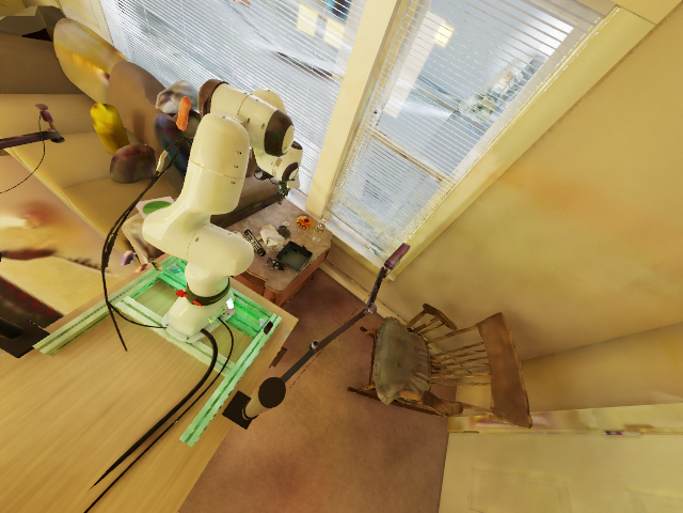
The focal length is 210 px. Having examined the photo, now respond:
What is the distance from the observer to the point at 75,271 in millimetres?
1363

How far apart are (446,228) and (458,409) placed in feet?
3.195

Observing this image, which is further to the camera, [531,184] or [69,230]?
[69,230]

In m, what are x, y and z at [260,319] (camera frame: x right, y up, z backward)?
(-0.311, -0.241, -0.810)

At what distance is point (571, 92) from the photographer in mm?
763

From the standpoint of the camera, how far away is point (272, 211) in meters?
1.527

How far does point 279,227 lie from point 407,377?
125.3 centimetres

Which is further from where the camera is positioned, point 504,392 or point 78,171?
point 78,171

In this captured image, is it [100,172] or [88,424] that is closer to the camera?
[88,424]

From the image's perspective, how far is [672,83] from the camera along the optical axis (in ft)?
2.192

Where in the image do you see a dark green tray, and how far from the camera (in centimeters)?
[301, 257], 136.6 centimeters

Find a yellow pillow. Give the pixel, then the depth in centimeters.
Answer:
[111, 128], 134.0 centimeters

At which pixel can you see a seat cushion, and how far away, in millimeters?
(393, 351), 1329 millimeters

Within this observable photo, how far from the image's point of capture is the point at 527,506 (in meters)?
0.983

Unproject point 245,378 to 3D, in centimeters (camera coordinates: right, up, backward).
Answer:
(-32.5, -41.5, -71.4)

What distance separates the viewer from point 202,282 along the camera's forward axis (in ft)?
1.910

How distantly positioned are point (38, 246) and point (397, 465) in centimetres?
274.2

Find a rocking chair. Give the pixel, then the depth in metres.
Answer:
[507, 373], 1.048 metres

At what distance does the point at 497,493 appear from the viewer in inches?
43.66

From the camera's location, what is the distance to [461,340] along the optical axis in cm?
168.1

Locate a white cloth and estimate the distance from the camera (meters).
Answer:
(279,243), 1.318 meters

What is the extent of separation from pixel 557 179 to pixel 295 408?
185.8 centimetres
